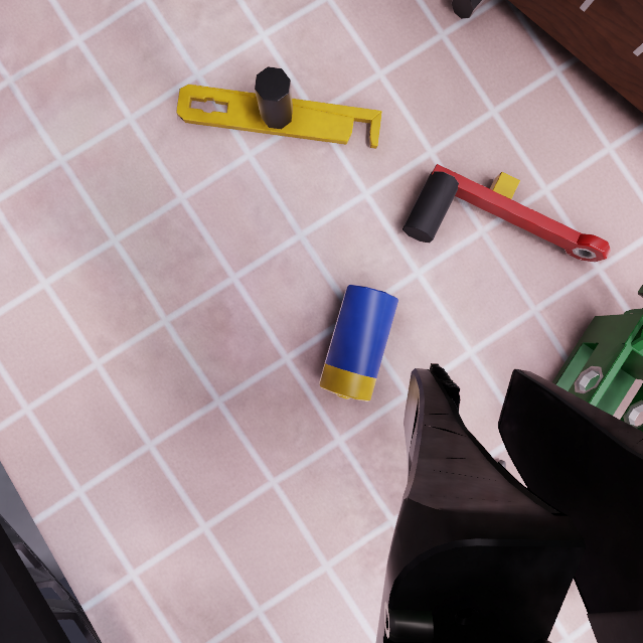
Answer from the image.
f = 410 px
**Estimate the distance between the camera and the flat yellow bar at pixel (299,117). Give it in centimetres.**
20.1 cm.

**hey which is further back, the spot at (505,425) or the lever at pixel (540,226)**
That's the lever at pixel (540,226).

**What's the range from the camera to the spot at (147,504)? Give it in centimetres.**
It's about 19.7 cm away.

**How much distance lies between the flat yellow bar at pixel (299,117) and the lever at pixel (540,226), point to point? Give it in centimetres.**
About 12.8 cm apart.

